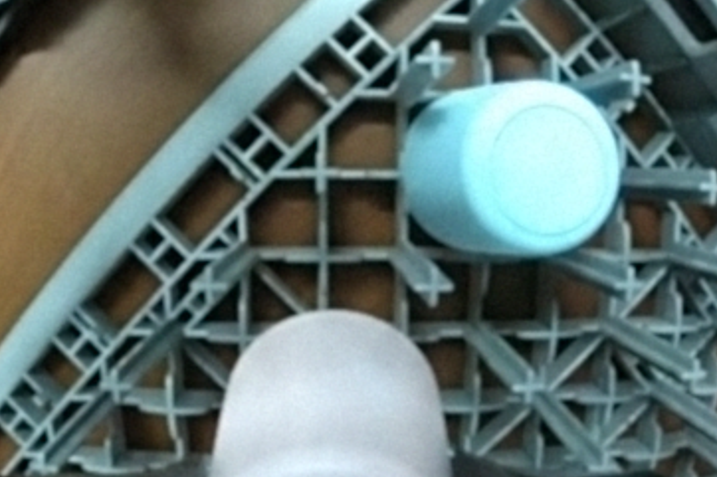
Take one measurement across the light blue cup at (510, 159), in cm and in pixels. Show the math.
Actual size ≈ 5.5 cm
Edge pixels: (510, 83), (510, 253)
Size in pixels = 253 - 83 = 170 px
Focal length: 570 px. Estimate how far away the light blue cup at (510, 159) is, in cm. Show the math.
Distance from the camera = focal length · actual size / size in pixels = 570 · 5.5 / 170 = 18.4 cm
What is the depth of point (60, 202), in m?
0.275
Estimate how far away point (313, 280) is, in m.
0.282
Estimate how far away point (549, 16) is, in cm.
26.1
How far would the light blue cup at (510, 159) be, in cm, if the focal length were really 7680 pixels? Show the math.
Distance from the camera = focal length · actual size / size in pixels = 7680 · 5.5 / 170 = 248.5 cm
